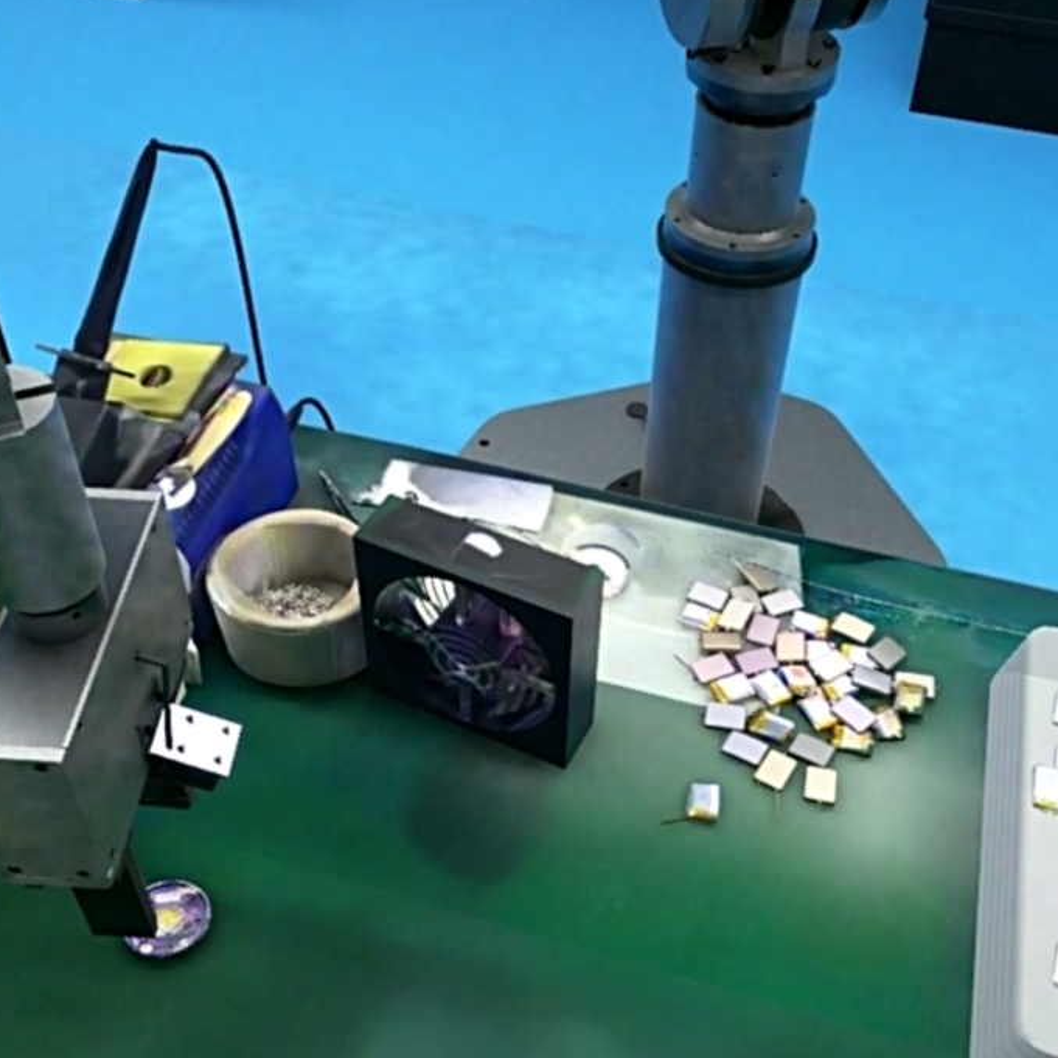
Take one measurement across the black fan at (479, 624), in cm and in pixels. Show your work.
Real span ≈ 14.0 cm
Edge pixels: (357, 574), (596, 673)
Span in the image = √((596 - 357)² + (673 - 574)²) = 259 px
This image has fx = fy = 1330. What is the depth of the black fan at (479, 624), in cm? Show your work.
Distance = focal length × real span / span in the image = 1330 × 14.0 / 259 = 71.9 cm
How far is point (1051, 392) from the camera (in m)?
2.225
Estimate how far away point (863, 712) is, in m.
0.778
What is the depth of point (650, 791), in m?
0.745
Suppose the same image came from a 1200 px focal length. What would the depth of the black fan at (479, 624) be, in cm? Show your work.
Distance = focal length × real span / span in the image = 1200 × 14.0 / 259 = 64.9 cm
